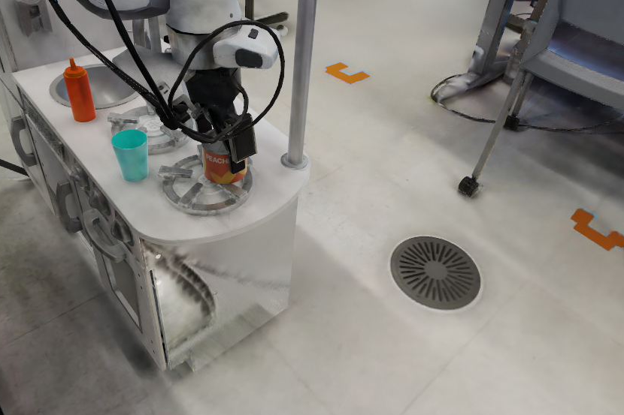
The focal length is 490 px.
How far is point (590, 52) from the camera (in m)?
1.398
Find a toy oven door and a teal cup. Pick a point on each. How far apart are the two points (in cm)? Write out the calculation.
Toy oven door: at (109, 256), depth ~ 76.6 cm
Teal cup: at (135, 157), depth ~ 70.7 cm
Gap in the image plane ~ 16.8 cm
Depth gap = 76.6 - 70.7 = 5.9 cm
Straight-line distance = sqrt(gap in the image plane**2 + depth gap**2) = sqrt(16.8**2 + 5.9**2) = 17.8 cm
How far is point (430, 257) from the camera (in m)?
1.277
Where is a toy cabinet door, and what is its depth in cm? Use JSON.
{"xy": [25, 142], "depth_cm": 110.4}
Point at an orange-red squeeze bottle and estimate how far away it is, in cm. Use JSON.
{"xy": [85, 111], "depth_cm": 82.4}
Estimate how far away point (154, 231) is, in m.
0.666
